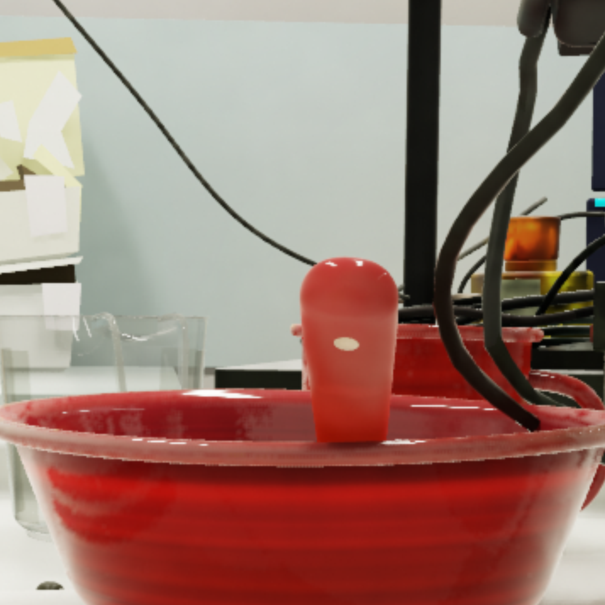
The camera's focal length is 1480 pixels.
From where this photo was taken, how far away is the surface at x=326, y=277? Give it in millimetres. 259 millimetres.
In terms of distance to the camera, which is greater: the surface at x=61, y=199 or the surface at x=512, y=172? The surface at x=61, y=199.
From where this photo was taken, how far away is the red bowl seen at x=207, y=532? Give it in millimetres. 315 millimetres.
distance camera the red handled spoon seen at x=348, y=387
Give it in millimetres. 284 millimetres.
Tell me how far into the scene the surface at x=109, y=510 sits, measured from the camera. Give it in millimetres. 326 millimetres.
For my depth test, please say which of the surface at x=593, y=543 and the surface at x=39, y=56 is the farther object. The surface at x=39, y=56.
